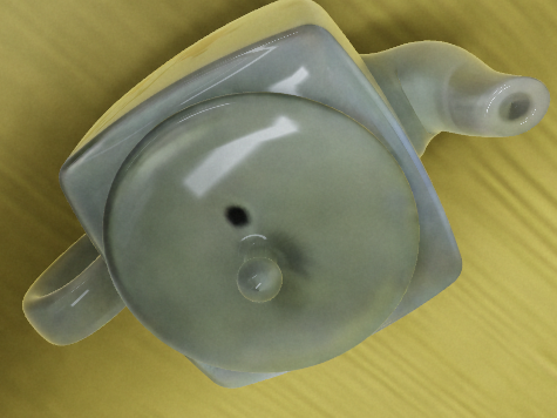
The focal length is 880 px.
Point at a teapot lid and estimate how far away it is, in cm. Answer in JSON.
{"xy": [222, 256], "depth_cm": 15.5}
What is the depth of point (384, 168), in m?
0.151
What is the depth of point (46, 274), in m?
0.193
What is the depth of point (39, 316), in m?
0.176
